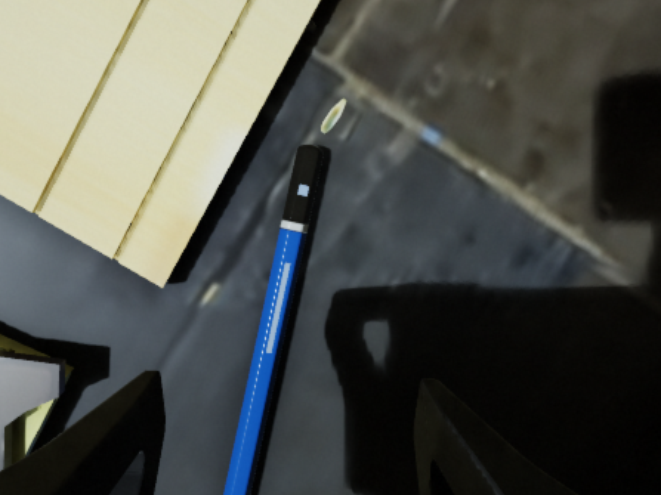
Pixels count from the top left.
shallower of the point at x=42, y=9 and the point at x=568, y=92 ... point at x=42, y=9
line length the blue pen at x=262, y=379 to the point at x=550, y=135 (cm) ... 11.6
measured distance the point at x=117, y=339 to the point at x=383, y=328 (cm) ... 8.1
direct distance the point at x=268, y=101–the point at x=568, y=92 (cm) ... 9.3
